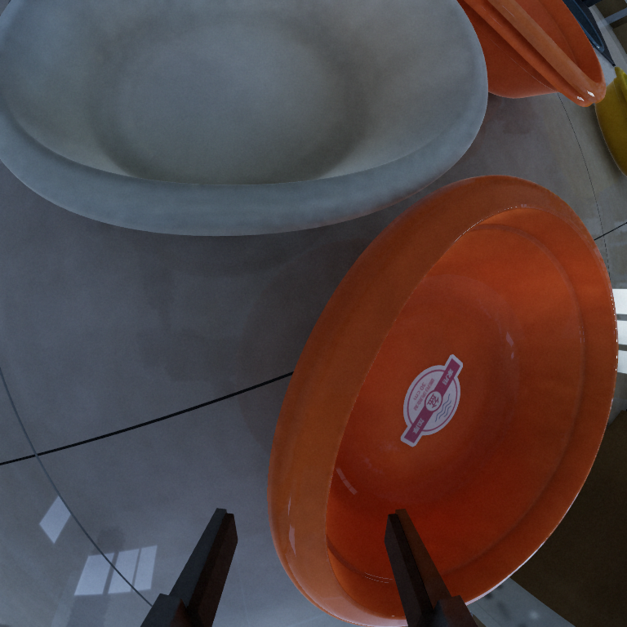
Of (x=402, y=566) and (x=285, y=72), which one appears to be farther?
(x=285, y=72)

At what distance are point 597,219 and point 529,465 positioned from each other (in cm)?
44.1

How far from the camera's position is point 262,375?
21.0cm

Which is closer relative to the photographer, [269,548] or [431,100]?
[431,100]

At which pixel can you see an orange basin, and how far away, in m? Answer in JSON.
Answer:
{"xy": [508, 423], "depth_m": 0.260}

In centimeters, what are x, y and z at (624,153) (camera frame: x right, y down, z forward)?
(65.3, -33.5, 35.0)

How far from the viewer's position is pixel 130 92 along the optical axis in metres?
0.165

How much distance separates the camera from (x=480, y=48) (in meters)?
0.124

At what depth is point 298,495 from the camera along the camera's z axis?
95 millimetres

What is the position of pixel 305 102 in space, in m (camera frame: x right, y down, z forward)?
(-0.006, -0.165, 0.205)

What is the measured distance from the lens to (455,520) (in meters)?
0.217

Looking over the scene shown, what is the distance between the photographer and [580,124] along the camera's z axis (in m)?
0.356

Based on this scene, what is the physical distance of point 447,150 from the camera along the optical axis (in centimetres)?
11.4

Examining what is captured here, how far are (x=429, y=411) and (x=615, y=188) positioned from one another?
674 mm

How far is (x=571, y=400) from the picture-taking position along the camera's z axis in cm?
21.1

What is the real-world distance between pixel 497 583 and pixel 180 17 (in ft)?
1.747

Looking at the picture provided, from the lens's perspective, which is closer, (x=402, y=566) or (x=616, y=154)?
(x=402, y=566)

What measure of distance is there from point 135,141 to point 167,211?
148 millimetres
